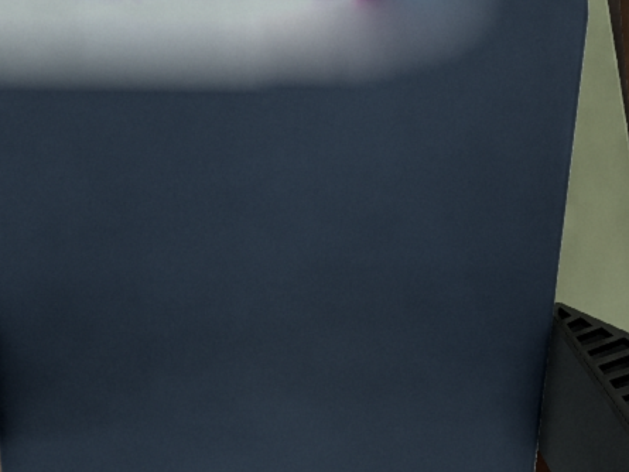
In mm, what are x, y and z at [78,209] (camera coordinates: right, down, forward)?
(-41, -5, 154)

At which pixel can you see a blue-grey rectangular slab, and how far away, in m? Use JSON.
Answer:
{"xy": [338, 259], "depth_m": 0.158}

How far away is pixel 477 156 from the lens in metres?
0.152

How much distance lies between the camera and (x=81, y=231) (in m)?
0.155

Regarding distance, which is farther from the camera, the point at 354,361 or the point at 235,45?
the point at 354,361

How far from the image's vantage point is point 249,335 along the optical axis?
16.3 centimetres

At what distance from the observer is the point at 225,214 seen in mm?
155

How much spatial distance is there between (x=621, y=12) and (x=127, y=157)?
0.184m

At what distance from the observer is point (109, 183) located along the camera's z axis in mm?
152

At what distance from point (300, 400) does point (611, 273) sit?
13.8 centimetres

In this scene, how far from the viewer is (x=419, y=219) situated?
15.6 centimetres

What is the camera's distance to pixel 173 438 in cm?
17.0

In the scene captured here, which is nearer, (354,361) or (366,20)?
(366,20)

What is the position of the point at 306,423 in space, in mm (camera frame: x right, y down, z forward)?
(-2, 36, 170)

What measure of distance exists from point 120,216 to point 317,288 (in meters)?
0.037

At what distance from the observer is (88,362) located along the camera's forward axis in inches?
6.46

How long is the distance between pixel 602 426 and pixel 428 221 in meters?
0.043
